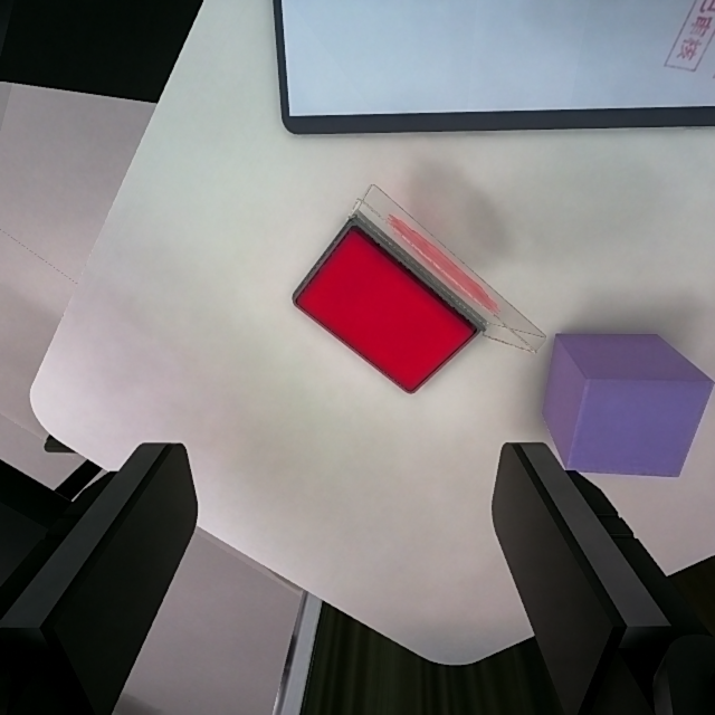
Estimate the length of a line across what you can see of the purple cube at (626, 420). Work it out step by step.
True size ≈ 9.4 cm
Endpoints: (624, 474), (631, 334)
Apparent size = √((631 - 624)² + (474 - 334)²) = 140 px
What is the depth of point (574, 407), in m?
0.258
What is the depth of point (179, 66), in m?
0.257
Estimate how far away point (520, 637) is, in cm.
46.2
